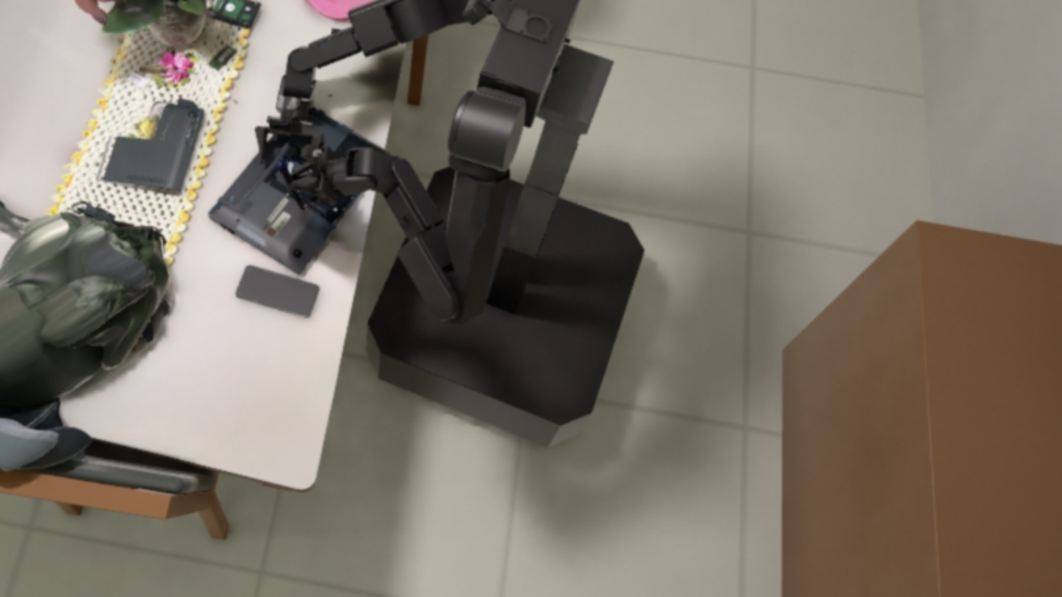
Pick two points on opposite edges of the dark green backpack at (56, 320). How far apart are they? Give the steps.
Actual span ≈ 40.5 cm
Edge pixels: (35, 404), (87, 202)
Apparent span = √((87 − 35)² + (404 − 202)²) = 209 px
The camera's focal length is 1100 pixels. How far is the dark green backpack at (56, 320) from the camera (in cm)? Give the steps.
Depth = focal length × actual span / apparent span = 1100 × 40.5 / 209 = 213.2 cm
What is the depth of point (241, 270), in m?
2.325
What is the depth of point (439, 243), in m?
2.108
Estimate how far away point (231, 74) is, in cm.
255.5
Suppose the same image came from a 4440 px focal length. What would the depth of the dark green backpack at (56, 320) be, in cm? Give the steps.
Depth = focal length × actual span / apparent span = 4440 × 40.5 / 209 = 860.4 cm
